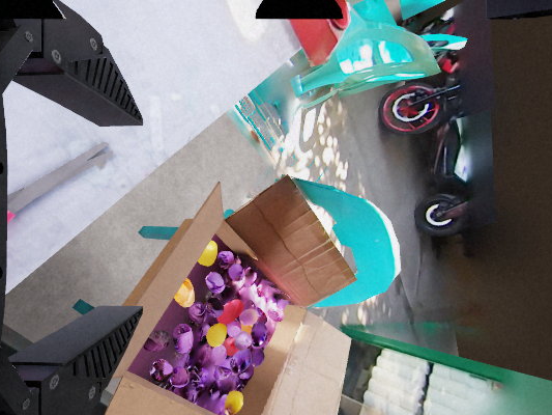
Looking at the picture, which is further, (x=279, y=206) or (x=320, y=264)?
(x=320, y=264)

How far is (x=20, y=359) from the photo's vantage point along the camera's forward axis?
0.104m

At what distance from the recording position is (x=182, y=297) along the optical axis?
518mm

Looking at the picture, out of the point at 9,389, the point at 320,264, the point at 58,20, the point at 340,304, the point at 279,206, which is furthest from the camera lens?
the point at 340,304

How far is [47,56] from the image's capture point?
0.096 meters

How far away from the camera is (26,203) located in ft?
0.647

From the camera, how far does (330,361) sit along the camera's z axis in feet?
2.377

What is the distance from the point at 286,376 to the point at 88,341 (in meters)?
0.650

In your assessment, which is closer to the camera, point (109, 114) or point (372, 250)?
point (109, 114)

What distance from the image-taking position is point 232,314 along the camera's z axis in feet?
1.979

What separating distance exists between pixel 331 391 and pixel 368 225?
41.0cm

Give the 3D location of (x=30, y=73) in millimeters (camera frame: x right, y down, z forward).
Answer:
(-94, -51, 104)

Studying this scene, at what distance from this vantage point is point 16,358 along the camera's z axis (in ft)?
0.343

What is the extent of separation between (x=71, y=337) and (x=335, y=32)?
0.537m

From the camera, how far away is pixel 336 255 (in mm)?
672

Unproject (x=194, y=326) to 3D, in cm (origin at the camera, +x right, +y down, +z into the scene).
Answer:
(-16.6, 24.0, 57.0)

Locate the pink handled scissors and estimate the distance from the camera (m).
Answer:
[25, 198], 0.197 m

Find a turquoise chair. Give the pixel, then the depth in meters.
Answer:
(347, 210), 0.584 meters

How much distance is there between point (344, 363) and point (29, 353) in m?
0.760
